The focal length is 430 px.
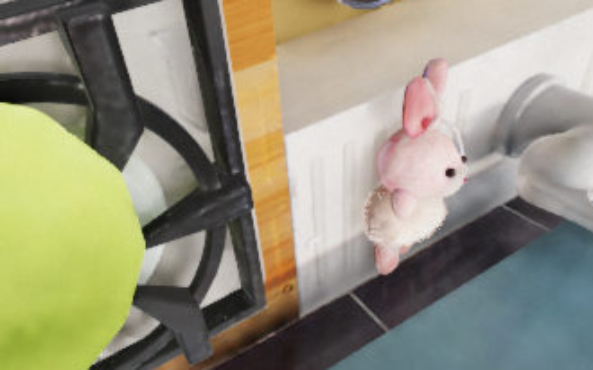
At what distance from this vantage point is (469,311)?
20.9 centimetres

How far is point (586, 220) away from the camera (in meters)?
0.20

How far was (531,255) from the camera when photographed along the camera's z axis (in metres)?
0.23

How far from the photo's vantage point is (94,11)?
0.286 ft

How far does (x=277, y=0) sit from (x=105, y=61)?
178 millimetres

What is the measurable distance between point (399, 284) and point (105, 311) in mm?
184

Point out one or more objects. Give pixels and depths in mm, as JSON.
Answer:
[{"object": "pink plush bunny", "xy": [408, 209], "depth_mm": 193}, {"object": "tap lever", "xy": [547, 167], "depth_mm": 217}, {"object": "lime green plate", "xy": [0, 272], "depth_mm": 96}]

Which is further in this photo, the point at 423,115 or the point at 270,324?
the point at 270,324

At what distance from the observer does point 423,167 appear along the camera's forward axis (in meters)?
0.19

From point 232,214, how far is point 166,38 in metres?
0.06

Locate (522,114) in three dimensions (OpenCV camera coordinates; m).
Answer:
(0.116, -0.038, 0.254)

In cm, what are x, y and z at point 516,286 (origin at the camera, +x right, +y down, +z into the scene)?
(9.7, 4.6, 21.9)

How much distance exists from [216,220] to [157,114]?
0.128 feet

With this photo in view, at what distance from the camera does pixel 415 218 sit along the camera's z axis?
0.674ft

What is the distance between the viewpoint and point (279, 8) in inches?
9.90

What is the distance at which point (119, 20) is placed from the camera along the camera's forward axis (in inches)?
4.25
